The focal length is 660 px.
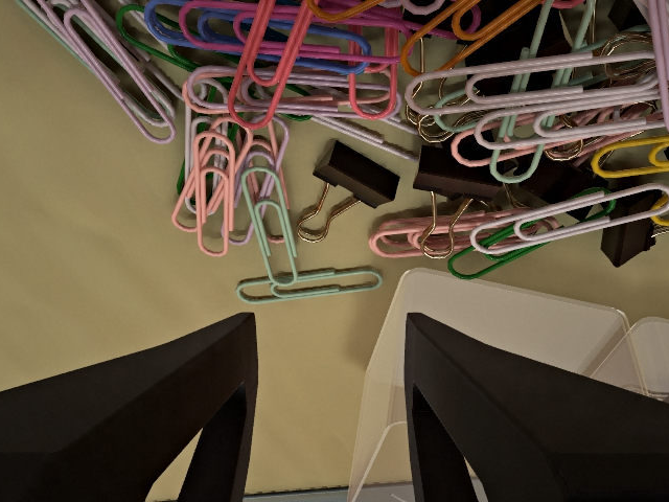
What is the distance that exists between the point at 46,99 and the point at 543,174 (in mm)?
128

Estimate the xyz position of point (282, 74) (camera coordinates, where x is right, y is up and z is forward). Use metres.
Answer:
(-0.011, 0.037, 0.140)

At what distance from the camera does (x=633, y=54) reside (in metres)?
0.12

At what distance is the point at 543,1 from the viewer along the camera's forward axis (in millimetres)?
123

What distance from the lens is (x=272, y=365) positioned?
0.822ft

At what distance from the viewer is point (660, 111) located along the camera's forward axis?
0.14 meters

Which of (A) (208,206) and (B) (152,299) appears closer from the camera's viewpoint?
(A) (208,206)

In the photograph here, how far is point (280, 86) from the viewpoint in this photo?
0.14 metres

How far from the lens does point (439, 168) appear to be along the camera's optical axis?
0.16m

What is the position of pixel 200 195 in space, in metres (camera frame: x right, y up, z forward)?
(-0.036, 0.015, 0.179)

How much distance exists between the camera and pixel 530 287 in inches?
7.92

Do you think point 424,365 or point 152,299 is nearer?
point 424,365

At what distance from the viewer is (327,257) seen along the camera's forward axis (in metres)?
0.20

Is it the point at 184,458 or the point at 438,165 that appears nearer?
the point at 438,165

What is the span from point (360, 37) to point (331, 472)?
22.7cm

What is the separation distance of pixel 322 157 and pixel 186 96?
1.56 inches

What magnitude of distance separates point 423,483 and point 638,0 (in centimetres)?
9.2
